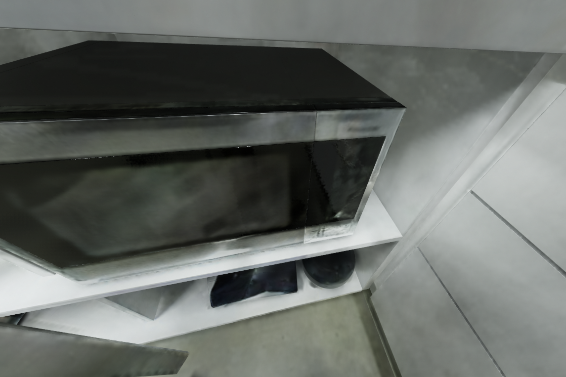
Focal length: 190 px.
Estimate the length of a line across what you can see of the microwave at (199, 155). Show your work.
True size ≈ 43.9 cm
Endpoints: (199, 44), (199, 263)
Apparent size = 263 - 44 = 219 px
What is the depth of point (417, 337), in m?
0.48
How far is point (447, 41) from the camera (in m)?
0.15
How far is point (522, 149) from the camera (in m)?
0.25
